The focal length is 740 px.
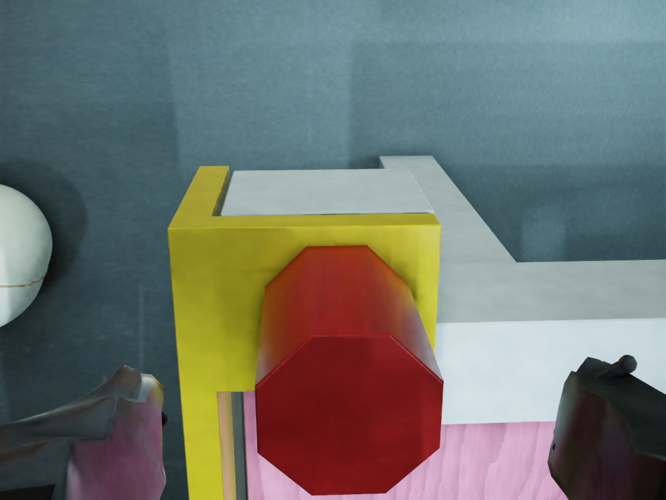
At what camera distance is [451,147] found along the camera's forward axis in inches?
9.78

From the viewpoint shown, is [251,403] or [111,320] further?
[111,320]

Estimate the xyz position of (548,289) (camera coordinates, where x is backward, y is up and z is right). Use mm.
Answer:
(-139, -7, 40)

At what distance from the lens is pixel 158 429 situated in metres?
0.086

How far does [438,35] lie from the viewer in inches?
9.28

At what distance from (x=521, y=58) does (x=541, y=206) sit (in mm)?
51

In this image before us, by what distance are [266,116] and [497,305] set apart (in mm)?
132

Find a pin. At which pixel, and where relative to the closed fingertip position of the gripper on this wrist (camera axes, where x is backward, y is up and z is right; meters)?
(329, 367), offset (0.008, 0.007, -0.004)

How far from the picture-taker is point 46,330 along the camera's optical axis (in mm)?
263

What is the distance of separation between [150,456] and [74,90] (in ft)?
0.593

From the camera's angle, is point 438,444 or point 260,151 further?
point 260,151

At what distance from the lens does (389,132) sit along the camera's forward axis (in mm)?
246

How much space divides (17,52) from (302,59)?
88 millimetres

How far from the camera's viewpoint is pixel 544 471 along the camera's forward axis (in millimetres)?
146

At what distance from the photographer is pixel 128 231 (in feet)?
0.828

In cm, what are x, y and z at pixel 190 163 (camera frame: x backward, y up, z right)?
(-24.6, 2.9, -4.7)

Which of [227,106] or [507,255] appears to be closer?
[507,255]

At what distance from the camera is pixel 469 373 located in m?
0.129
